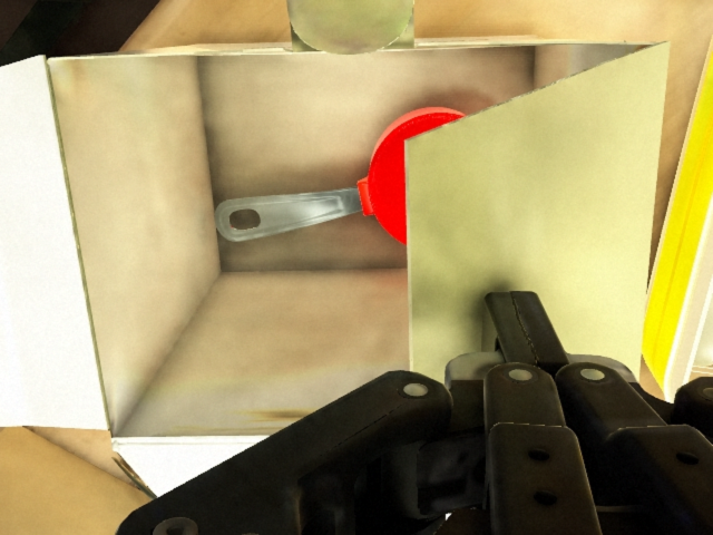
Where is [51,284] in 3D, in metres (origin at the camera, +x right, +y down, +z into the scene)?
(-0.086, 0.005, 0.203)

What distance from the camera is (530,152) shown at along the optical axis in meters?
0.162

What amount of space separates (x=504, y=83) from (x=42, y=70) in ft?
0.690

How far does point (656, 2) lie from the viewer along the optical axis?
1.037ft

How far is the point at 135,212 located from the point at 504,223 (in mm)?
133

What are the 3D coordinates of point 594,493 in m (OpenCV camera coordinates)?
(0.041, 0.039, 0.124)

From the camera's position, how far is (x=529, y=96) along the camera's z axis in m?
0.156

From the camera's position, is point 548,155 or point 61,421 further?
point 61,421

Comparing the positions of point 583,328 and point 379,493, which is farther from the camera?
point 583,328

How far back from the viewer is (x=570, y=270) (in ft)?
0.585

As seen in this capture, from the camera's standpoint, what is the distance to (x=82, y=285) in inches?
7.94

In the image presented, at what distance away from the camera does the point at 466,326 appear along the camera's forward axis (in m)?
0.167

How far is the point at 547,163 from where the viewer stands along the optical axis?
0.165 m

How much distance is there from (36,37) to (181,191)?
1.004 metres

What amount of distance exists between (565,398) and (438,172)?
56mm

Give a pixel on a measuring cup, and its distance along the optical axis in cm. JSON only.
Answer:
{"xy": [391, 197], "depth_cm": 34.3}

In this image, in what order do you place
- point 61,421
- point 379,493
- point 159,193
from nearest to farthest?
point 379,493 < point 61,421 < point 159,193

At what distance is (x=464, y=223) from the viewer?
159mm
